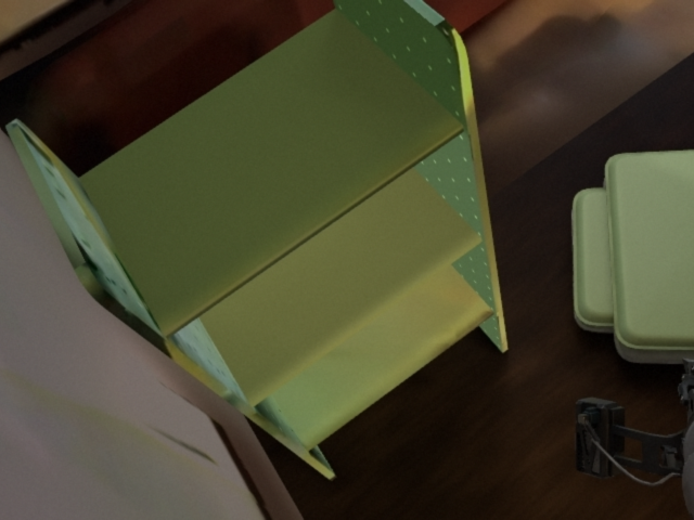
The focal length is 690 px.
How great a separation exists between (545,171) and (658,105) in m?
0.209

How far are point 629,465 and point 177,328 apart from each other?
404mm

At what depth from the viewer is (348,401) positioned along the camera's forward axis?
83.7 centimetres

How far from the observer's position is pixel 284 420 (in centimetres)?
81.7

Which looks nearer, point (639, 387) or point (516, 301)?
point (639, 387)

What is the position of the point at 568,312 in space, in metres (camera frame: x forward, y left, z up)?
(0.954, -0.308, -0.073)

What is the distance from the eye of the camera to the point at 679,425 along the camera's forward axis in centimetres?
84.9

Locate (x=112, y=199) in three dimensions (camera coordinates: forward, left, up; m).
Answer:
(0.599, 0.202, 0.052)

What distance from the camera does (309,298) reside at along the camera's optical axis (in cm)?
70.8

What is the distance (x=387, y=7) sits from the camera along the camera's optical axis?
52.9cm

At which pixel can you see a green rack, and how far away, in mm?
[264,294], 725 mm

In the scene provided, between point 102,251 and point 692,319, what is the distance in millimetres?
698

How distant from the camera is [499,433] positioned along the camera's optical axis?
0.899m

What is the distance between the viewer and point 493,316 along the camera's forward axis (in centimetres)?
86.1

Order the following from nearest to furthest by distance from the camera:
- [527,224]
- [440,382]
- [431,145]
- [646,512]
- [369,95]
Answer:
1. [431,145]
2. [369,95]
3. [646,512]
4. [440,382]
5. [527,224]

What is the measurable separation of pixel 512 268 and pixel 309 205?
54.1cm

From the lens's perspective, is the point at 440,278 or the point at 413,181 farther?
the point at 440,278

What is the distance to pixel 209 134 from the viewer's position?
0.607 m
